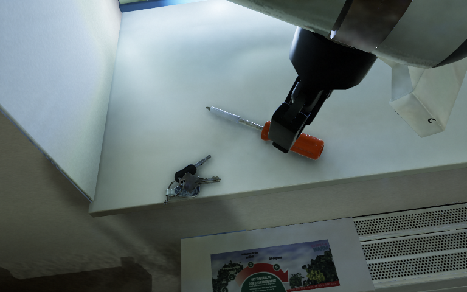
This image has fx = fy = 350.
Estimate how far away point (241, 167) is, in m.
0.485
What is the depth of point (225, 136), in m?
0.519
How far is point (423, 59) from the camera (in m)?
0.143
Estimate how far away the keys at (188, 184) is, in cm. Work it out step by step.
Actual size ≈ 4.3 cm
Edge pixels: (181, 169), (195, 197)
Size in the image = sqrt((195 - 181)^2 + (197 - 169)^2) = 31 px
Depth = focal length * actual size / size in the image = 350 * 4.3 / 31 = 48.5 cm
